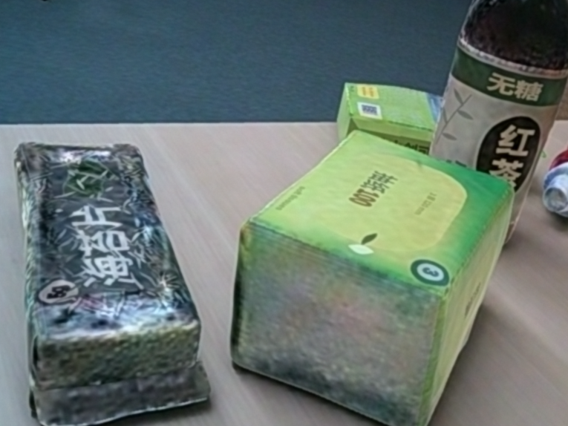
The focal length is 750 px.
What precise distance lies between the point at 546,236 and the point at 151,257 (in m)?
0.292

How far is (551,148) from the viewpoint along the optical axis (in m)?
0.656

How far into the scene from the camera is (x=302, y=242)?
0.962 ft

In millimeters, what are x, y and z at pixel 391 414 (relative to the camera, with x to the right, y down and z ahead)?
(45, 84, 310)

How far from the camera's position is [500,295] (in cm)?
42.4

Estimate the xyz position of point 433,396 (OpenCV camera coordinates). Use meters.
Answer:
(0.062, 0.077, 0.309)

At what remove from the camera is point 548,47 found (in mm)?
400

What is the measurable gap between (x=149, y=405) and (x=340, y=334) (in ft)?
0.259

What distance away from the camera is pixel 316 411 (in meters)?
0.319

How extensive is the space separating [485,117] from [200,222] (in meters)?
0.175

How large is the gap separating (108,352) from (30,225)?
84mm

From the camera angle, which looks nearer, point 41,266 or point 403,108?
point 41,266

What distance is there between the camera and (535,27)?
0.397 metres

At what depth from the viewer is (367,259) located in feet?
0.944

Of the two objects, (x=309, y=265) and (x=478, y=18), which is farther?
(x=478, y=18)

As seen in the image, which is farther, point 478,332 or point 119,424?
point 478,332

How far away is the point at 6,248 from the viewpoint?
15.04 inches
